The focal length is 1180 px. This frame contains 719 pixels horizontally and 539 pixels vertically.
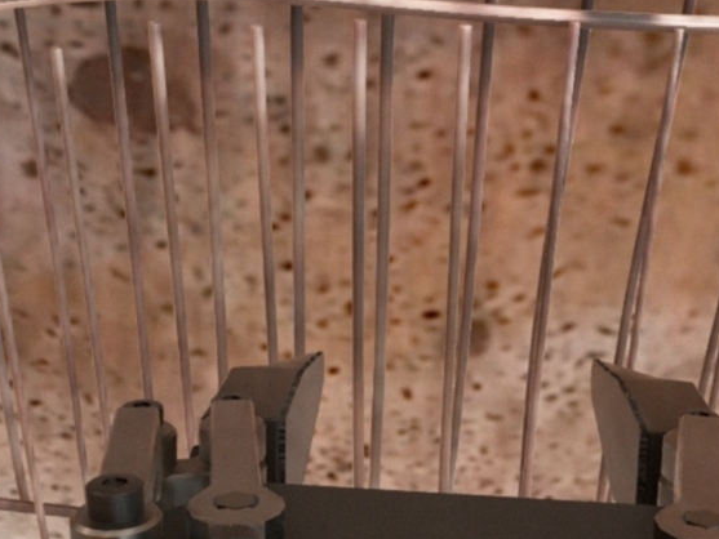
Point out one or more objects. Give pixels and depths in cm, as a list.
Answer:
- wire grill rack [390, 4]: 22.5 cm

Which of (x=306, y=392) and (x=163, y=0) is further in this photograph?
(x=163, y=0)

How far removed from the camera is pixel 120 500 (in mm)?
125

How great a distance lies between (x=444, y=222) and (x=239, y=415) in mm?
148

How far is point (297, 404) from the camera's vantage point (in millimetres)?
198

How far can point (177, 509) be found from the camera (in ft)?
0.47

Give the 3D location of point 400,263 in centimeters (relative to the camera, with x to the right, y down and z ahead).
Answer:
(1.1, -0.2, 30.9)

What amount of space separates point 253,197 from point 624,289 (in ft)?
0.33

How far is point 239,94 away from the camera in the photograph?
0.28m

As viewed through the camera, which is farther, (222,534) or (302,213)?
(302,213)

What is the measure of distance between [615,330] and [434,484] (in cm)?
8.2

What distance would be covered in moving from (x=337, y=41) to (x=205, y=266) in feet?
0.25

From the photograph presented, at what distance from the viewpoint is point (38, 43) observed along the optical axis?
273 mm

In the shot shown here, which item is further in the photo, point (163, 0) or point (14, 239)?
point (14, 239)

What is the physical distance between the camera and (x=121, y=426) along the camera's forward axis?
0.510ft

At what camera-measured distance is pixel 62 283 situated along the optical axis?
0.29 meters

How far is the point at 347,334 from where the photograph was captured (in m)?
0.33

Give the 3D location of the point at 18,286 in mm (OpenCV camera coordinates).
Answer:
(-93, 5, 322)
